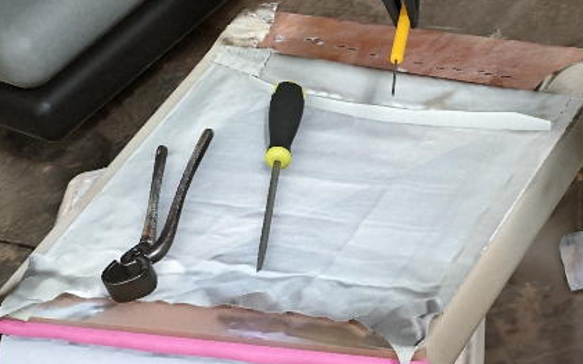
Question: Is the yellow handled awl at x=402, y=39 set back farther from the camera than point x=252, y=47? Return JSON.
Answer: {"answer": false}

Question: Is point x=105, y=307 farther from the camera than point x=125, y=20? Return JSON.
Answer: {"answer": false}

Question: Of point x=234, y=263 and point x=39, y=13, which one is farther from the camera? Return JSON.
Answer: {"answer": "point x=39, y=13"}

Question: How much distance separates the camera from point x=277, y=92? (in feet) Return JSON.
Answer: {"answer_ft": 5.8}

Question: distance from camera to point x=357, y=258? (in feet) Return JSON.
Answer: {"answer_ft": 5.1}

